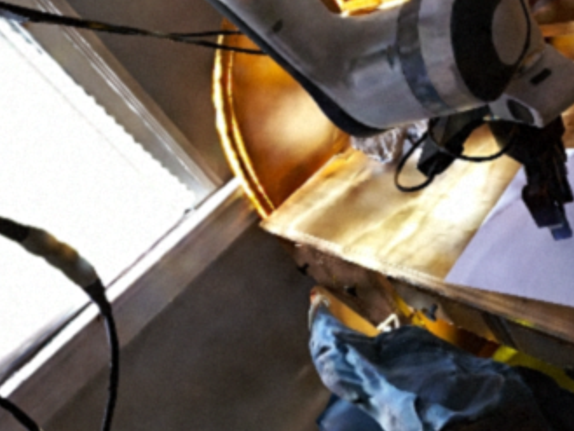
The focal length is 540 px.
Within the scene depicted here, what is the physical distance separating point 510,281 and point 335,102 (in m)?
0.325

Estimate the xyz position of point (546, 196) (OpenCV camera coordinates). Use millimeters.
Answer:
(262, -22, 500)

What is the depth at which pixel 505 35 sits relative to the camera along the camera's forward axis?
0.390m

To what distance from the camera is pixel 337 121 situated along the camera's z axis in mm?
483

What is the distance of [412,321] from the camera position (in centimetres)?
96.8

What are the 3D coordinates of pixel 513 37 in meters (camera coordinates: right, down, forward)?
(0.176, -0.138, 0.398)

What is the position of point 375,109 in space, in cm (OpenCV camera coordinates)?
(7.8, -8.8, 45.2)

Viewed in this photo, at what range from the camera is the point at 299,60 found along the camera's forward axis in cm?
43.7

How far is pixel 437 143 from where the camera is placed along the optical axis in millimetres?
515

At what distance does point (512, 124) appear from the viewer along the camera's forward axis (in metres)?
0.500

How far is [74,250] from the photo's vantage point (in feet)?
0.981

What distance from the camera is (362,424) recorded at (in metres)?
0.668

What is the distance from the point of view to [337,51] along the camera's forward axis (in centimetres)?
45.2
